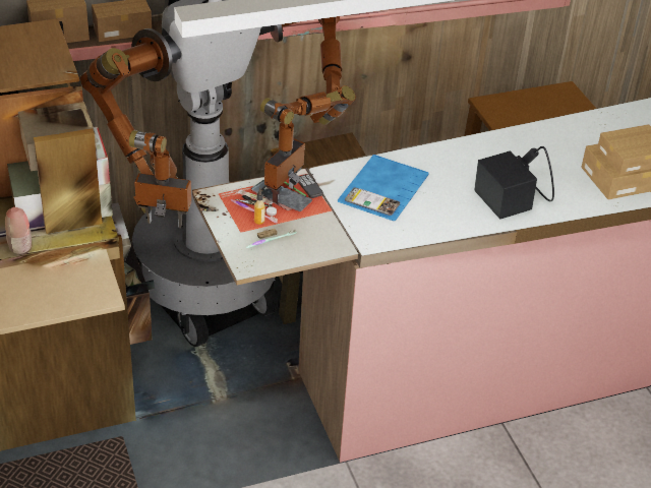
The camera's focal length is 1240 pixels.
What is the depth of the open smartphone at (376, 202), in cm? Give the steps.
Actual span: about 16.2 cm
Edges: (349, 193), (396, 209)
Span in the image = sqrt((396 - 349)^2 + (209 - 193)^2) = 50 px
Distance from the camera = focal length * actual span / span in the image = 1240 * 16.2 / 50 = 401.8 cm
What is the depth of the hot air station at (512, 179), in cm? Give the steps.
Actual span: about 19.9 cm
Edges: (505, 151), (522, 212)
Span in the image = sqrt((522 - 505)^2 + (212 - 151)^2) = 63 px
Distance from the camera = focal length * actual span / span in the image = 1240 * 19.9 / 63 = 391.7 cm
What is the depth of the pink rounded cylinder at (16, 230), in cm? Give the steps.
Actual span: about 7.0 cm
Edges: (6, 231), (30, 229)
Span in the image = sqrt((30 - 6)^2 + (231 - 229)^2) = 24 px
Distance from the camera = focal length * actual span / span in the image = 1240 * 7.0 / 24 = 361.7 cm
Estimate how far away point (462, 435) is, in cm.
438.9
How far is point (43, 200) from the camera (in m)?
3.705
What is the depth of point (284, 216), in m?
3.783
